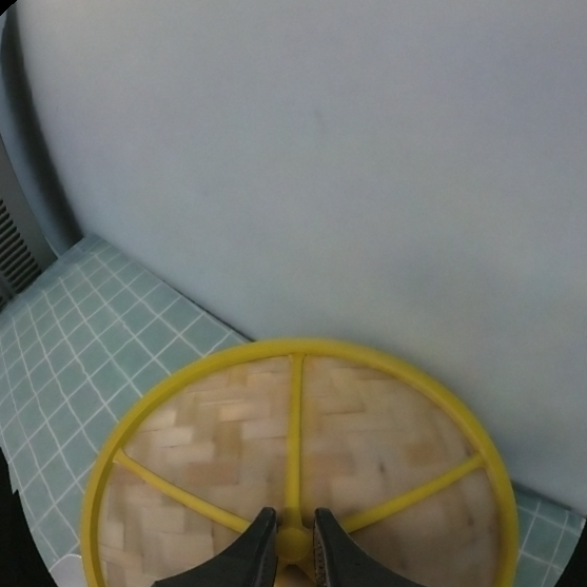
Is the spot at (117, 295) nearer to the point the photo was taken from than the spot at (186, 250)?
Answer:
no
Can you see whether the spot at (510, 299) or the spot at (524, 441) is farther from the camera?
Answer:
spot at (524, 441)
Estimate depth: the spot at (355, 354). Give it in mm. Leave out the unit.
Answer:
184
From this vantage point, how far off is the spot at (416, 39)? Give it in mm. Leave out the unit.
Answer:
76
